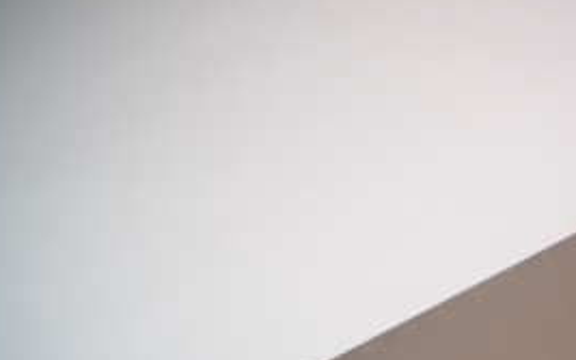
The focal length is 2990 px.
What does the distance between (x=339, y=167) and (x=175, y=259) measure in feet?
0.109

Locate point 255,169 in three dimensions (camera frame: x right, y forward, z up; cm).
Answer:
(-0.6, 52.6, 0.2)

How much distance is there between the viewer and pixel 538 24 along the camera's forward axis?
531 millimetres

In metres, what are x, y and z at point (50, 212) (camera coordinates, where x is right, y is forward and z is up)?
(-0.041, 0.524, -0.006)

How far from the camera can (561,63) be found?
1.740 feet

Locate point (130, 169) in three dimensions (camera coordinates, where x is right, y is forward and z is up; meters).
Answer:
(-0.028, 0.525, 0.002)

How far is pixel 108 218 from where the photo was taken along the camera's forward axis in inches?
20.64

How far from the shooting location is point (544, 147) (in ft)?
1.734

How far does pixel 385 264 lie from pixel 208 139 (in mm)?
38

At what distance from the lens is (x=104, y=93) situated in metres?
0.526

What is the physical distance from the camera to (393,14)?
1.738 feet

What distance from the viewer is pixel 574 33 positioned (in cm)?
53.1

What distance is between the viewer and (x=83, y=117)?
0.526m

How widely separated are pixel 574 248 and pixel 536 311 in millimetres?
24

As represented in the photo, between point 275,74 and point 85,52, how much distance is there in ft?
0.110

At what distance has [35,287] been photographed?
20.57 inches
